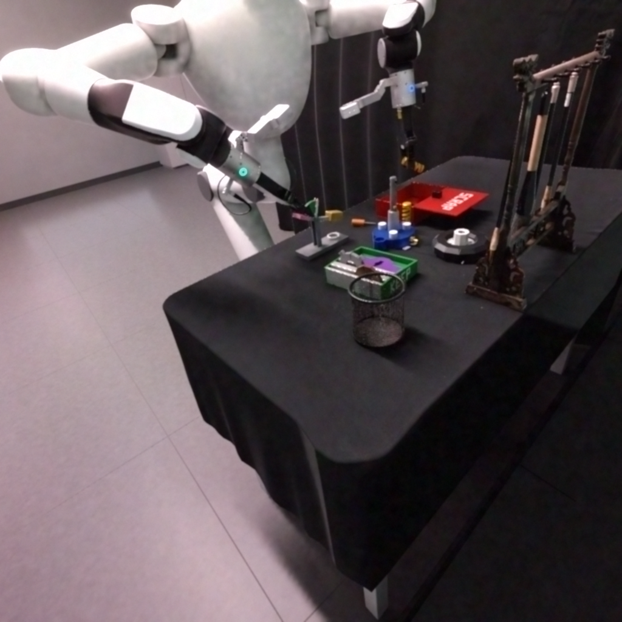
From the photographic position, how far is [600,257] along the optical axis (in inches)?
35.99

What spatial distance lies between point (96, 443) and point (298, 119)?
1.942 metres

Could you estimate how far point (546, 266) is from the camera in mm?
752

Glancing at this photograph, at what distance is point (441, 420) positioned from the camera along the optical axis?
55.5cm

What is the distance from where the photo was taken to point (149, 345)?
195.7 cm

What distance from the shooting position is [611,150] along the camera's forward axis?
1.173m

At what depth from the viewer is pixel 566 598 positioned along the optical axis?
913 millimetres

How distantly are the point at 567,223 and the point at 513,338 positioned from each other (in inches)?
11.67

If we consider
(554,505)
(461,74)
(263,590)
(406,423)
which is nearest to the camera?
(406,423)

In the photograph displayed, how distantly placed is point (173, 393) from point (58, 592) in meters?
0.733

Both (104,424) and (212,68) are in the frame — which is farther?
(104,424)

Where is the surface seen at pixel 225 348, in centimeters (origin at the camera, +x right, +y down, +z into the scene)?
(-15.1, 6.5, 66.8)

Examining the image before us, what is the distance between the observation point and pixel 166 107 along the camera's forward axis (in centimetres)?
60.6

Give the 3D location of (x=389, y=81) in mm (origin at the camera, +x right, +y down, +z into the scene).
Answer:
(187, -548, 912)

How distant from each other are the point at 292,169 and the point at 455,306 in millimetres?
750

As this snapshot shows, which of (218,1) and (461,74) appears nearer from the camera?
(218,1)

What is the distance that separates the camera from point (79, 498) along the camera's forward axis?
129.4cm
